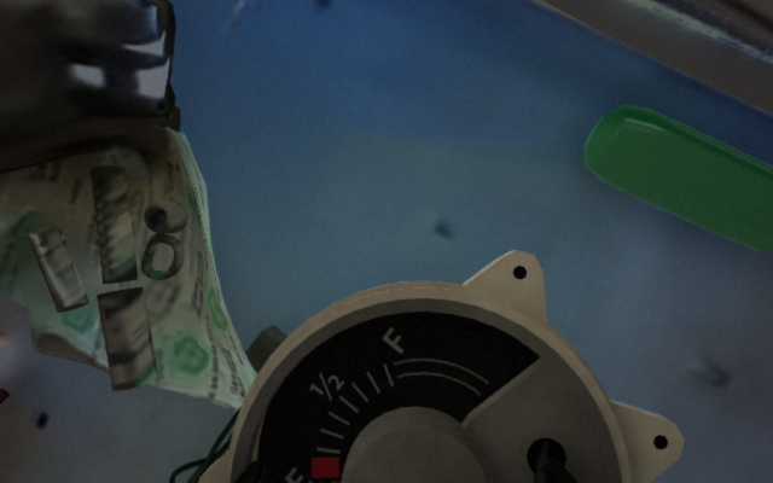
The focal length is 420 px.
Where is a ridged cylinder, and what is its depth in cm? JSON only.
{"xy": [115, 199], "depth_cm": 13.7}
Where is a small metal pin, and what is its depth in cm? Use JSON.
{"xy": [56, 273], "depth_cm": 13.8}
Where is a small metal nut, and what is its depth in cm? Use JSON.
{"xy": [155, 220], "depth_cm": 13.8}
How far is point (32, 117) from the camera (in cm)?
11.2
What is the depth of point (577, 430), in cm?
9.4
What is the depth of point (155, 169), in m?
0.146
